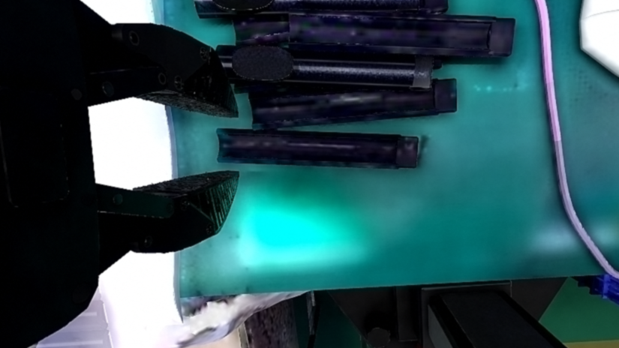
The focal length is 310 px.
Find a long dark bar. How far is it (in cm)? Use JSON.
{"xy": [288, 111], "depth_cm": 20.0}
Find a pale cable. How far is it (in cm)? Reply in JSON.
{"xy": [605, 263], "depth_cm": 21.4}
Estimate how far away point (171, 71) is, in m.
0.118
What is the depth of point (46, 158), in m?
0.061
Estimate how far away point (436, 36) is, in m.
0.182
